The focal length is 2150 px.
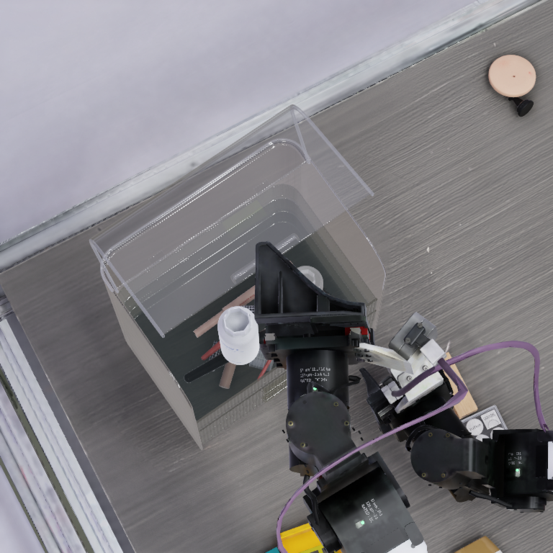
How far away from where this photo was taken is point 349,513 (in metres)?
1.91

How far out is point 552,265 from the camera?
8.260ft

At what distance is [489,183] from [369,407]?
30.5 cm

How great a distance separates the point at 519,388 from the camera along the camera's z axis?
8.151 feet

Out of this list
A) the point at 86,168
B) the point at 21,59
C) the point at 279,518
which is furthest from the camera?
the point at 86,168

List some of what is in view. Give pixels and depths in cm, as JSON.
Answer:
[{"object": "makeup sponge", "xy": [513, 72], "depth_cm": 255.6}, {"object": "white bottle", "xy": [243, 325], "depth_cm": 225.8}]

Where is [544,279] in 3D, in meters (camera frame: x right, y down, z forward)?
(0.314, 0.004, 2.514)

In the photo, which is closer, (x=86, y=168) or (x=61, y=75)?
(x=61, y=75)

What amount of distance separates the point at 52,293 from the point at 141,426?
0.19 metres

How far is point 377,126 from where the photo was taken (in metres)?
2.56

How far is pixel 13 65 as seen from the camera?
2.05 metres

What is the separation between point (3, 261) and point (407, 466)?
0.54 metres

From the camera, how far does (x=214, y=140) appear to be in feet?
8.49

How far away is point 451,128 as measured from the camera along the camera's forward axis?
2.56 meters

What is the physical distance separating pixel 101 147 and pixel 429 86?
1.377ft

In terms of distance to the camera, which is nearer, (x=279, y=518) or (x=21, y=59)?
(x=279, y=518)

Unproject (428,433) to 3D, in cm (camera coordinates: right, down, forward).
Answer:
(16.0, 16.5, 225.5)

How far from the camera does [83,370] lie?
2.49m
